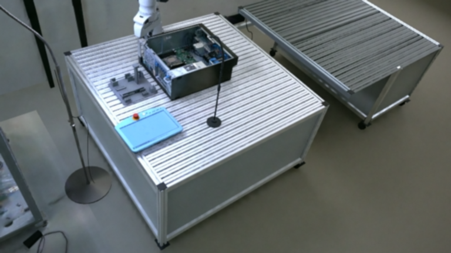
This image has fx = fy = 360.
Would you mind estimating how wide the teach pendant is (cm)? Digits only.
Answer: 30
If I'm looking through this camera, how far away is the open computer case at (x=155, y=57) (cm)? Digits only.
Answer: 209
